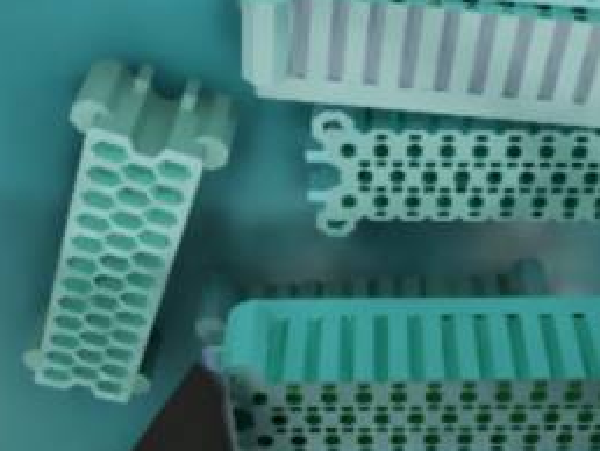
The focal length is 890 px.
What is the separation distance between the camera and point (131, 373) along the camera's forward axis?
0.430 ft

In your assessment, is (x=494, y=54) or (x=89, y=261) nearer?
(x=494, y=54)

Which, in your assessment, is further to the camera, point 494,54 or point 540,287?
point 540,287

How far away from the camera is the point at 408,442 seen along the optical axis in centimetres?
10.3

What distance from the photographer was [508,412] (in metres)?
0.098

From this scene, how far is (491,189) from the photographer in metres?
0.106

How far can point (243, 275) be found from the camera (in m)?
0.135

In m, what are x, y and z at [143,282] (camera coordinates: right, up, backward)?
(-0.021, -0.008, -0.120)

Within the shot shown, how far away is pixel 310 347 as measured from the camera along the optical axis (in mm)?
101

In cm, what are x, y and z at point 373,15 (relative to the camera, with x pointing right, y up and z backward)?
(0.8, 2.2, -9.0)

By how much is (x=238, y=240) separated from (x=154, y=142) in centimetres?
2.7

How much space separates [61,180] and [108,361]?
27mm

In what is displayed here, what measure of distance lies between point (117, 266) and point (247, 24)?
0.140 feet

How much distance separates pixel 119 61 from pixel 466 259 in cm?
5.6

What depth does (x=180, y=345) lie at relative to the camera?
0.146 metres

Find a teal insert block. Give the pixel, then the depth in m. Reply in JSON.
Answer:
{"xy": [89, 317], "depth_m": 0.126}

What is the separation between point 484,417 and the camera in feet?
0.330
